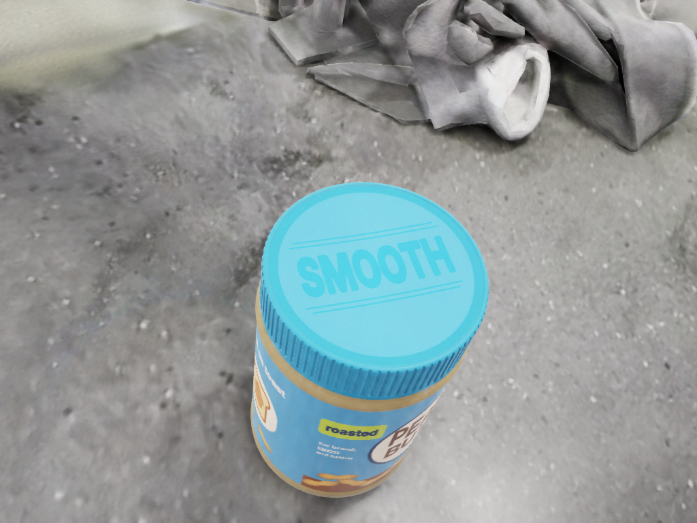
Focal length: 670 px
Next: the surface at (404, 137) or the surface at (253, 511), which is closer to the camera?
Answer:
the surface at (253, 511)
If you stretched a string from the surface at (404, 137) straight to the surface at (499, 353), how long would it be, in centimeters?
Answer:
approx. 15.6cm
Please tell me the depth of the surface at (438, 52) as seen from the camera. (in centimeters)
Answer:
approx. 41.4cm
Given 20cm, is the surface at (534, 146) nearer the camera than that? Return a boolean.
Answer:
false
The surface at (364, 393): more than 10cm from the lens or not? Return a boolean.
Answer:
true
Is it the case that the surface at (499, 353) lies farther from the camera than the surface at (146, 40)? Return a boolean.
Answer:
false
